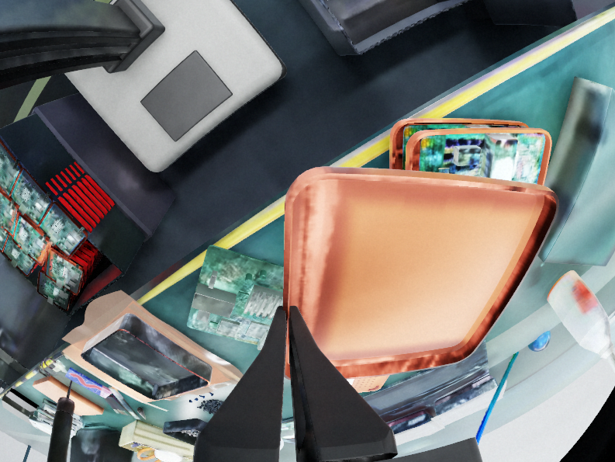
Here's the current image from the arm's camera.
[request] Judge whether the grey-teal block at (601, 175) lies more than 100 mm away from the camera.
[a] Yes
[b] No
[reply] a
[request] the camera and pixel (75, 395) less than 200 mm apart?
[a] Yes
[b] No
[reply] b
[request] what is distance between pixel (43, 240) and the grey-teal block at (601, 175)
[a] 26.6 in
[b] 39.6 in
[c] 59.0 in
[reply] b
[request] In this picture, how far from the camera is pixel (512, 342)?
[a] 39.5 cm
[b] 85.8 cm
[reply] a
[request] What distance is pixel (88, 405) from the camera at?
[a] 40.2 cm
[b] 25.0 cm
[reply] a
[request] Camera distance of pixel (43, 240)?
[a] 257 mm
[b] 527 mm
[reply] b
